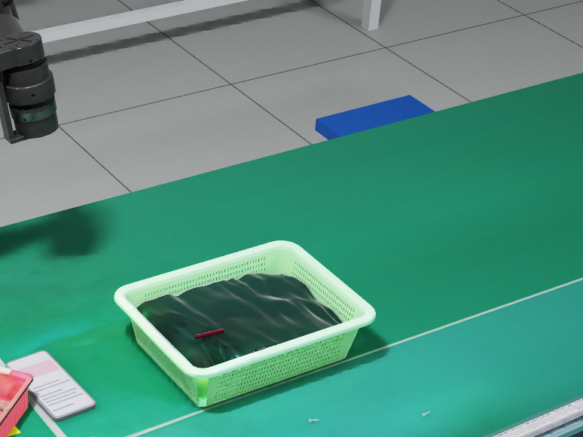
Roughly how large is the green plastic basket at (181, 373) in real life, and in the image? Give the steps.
True span ~ 32.9 cm
Edges: (146, 352), (346, 285)
Span in pixels = sqrt((346 - 146)**2 + (352 - 285)**2) = 211 px
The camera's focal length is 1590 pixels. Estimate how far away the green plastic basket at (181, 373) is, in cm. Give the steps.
Distance from the camera = focal length * true span / span in pixels = 1590 * 32.9 / 211 = 247.9 cm
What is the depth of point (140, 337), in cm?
243.0
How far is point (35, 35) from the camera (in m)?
2.337
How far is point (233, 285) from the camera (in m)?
2.487
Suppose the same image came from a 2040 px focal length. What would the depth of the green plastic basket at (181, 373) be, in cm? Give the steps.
Distance from the camera = focal length * true span / span in pixels = 2040 * 32.9 / 211 = 318.1 cm
